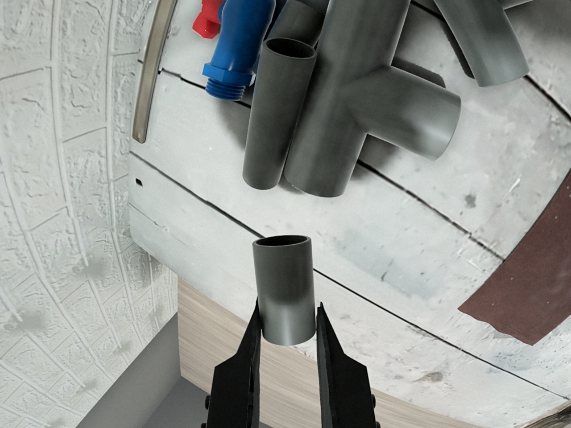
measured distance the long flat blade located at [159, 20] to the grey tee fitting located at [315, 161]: 5.6 inches
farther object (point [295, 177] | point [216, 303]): point [216, 303]
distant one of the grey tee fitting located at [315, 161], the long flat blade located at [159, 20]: the long flat blade
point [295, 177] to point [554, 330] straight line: 9.2 inches
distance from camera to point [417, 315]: 6.7 inches
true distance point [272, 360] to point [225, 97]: 33.4 inches
